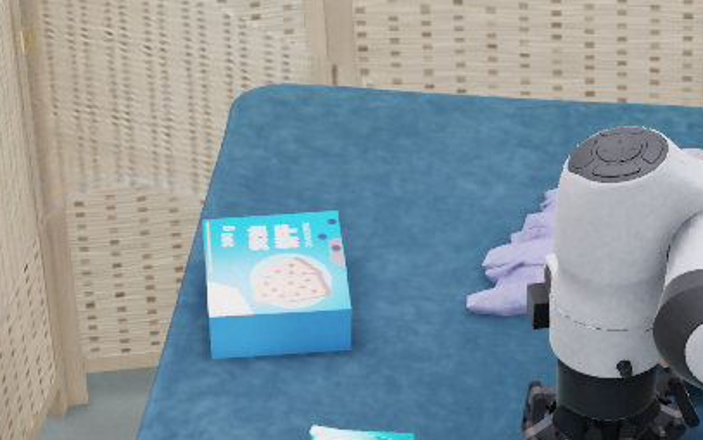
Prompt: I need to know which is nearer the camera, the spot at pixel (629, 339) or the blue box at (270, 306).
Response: spot at pixel (629, 339)

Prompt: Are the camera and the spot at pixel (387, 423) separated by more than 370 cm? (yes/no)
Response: No.

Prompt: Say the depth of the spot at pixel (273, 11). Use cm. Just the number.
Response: 332

